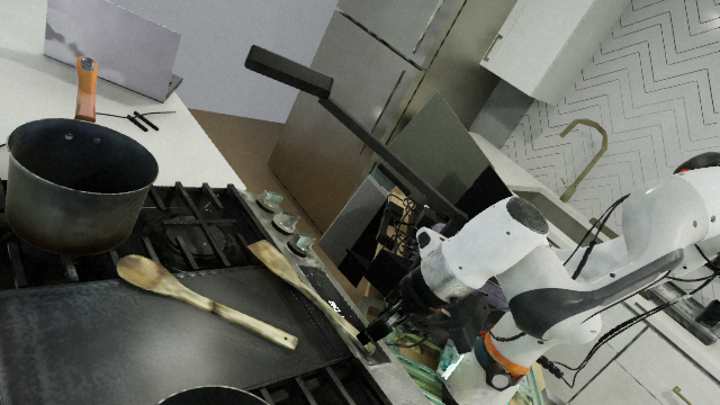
What's the camera depth reading for the stovetop grate at x=334, y=377, in cm? Digits only.
Answer: 72.0
Quick one: the open laptop at x=107, y=25 or the range knob at x=299, y=239, which is farther out from the camera?
Answer: open laptop
what is distance of the spot at pixel x=276, y=363 to the camera
Report lengths in cm. Digits only.
Answer: 69.9
Which lies at the greater depth: the wooden spatula at x=288, y=271 or the large grey pot at x=97, y=204?
Answer: wooden spatula
Find the distance between the wooden spoon at x=143, y=271 and the camera. Report lengths in cm. Digits only.
Answer: 71.6
From the camera's point of view, is the spot at pixel x=438, y=44 or the spot at pixel x=367, y=196 farther away?
Answer: spot at pixel x=438, y=44
how far away is the spot at pixel x=452, y=140 from the camera in this shot
Report lengths in cm. Digits only.
Answer: 190.5
how far away is the spot at pixel x=90, y=360 from the camera in this shot
Report lengths in cm. Digits only.
Answer: 57.0
